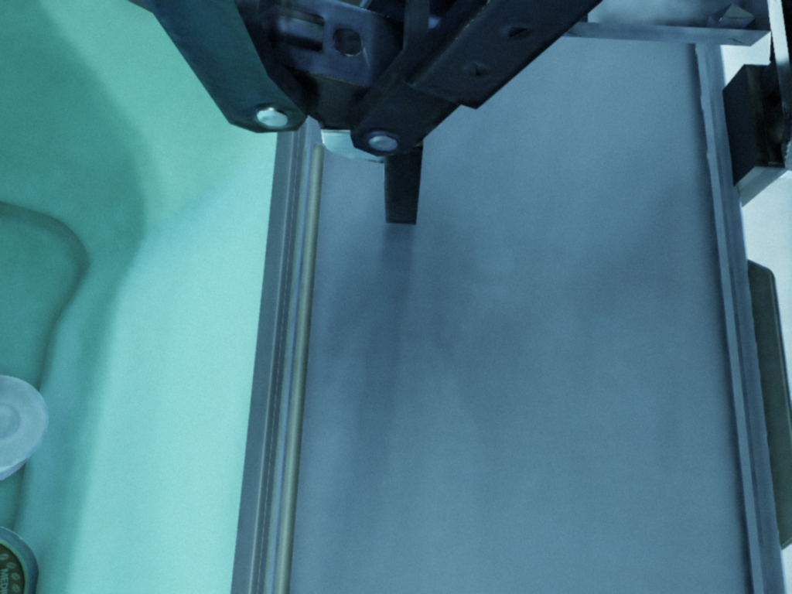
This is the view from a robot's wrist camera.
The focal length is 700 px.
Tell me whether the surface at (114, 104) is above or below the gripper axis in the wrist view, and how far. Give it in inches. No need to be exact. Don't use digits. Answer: Up: three inches.
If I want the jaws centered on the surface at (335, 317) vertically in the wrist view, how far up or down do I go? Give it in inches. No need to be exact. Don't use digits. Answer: Down: one inch.
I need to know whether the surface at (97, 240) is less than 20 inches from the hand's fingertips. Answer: Yes.
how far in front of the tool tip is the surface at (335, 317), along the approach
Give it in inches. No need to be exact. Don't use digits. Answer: One inch.
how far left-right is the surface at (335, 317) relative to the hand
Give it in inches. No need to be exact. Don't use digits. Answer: Left: two inches.
